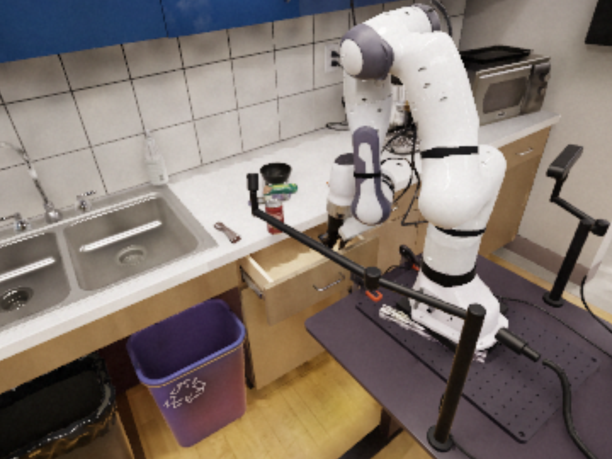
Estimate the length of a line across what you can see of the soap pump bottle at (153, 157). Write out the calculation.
Real span ≈ 22.7 cm
Edge pixels: (146, 127), (160, 184)
Apparent span = √((160 − 146)² + (184 − 127)²) = 59 px
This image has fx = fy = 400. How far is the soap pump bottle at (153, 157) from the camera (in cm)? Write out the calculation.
Depth = focal length × real span ÷ apparent span = 400 × 22.7 ÷ 59 = 153.9 cm
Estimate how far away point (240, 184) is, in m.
1.561
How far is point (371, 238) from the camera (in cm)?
128.2
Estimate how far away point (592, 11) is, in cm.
169.1
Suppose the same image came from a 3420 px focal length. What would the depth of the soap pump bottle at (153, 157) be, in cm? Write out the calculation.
Depth = focal length × real span ÷ apparent span = 3420 × 22.7 ÷ 59 = 1315.8 cm
